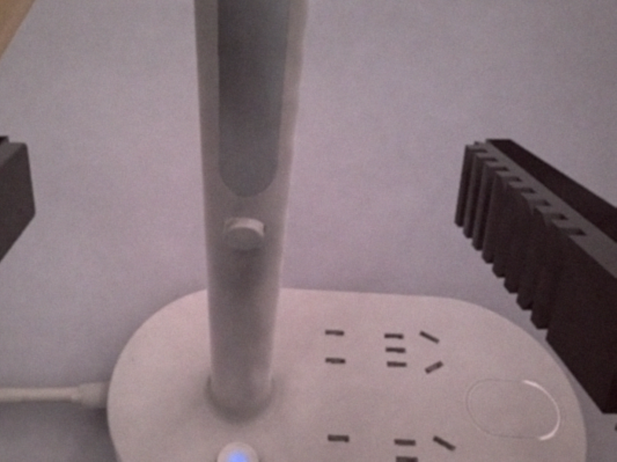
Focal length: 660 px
Q1. From the wrist camera view, is the surface at x=344, y=59 on the gripper's left side? Answer yes or no.
A1. no

Q2. How distant is the surface at x=103, y=177 from the gripper fingertips?
A2. 274 mm

Q3. side-to-side offset of the surface at x=445, y=81 from fingertips
A3. 129 mm right

Q4. remaining end effector advance to the surface at x=445, y=81?
A4. 327 mm

Q5. What is the forward (approach-axis) distance from the jaw tips to the surface at x=344, y=59?
A5. 346 mm

